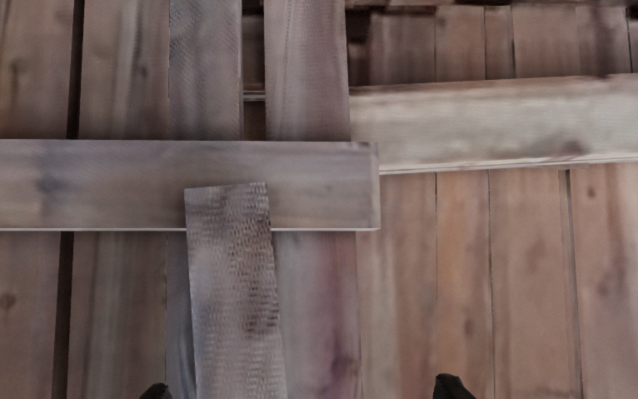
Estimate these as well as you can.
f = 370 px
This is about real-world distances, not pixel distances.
Input: How far is it from the spot at pixel column 311, row 138 over to the spot at pixel column 27, row 4? Tell me briefly.
Output: It comes to 8.2 inches.
Input: How far is it from the spot at pixel column 489, row 109 over to the spot at pixel column 124, row 236? Tell me briefly.
Output: It comes to 10.3 inches.
Input: How far is it from the spot at pixel column 209, row 127 over to the spot at pixel column 200, row 277? Tell me briefly.
Output: It comes to 4.2 inches.
Input: The spot at pixel column 209, row 127 is how far from the camera? Tell me briefly.
Output: Estimated at 9.3 inches.
Input: Work out how far the spot at pixel column 124, row 236 is from the camera's viewpoint. Tell me briefly.
Output: It's roughly 8.7 inches from the lens.
Input: Estimate the camera's range to the spot at pixel column 200, row 277. Tell me briefly.
Output: 6.7 inches, roughly.
Input: Find the depth of the spot at pixel column 348, row 286. Tell me briefly.
Output: That's 9.0 inches.
Input: Estimate the camera's range to the spot at pixel column 27, row 4. Tell me briefly.
Output: It's roughly 9.5 inches from the lens.
